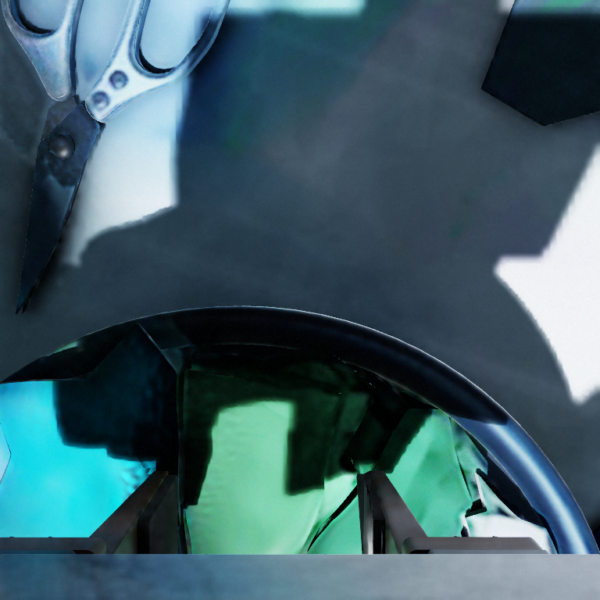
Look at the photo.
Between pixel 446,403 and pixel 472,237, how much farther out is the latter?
That's about 7.7 centimeters.
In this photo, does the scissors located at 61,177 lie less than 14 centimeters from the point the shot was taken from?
no
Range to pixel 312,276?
The camera is 28.3 centimeters from pixel 312,276.
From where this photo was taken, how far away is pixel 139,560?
It's about 11.2 centimeters away.
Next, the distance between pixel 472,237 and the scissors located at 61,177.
It's about 18.1 centimeters.
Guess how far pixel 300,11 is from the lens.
Its depth is about 26.9 centimeters.
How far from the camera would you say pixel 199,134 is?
Estimated at 27.6 centimeters.
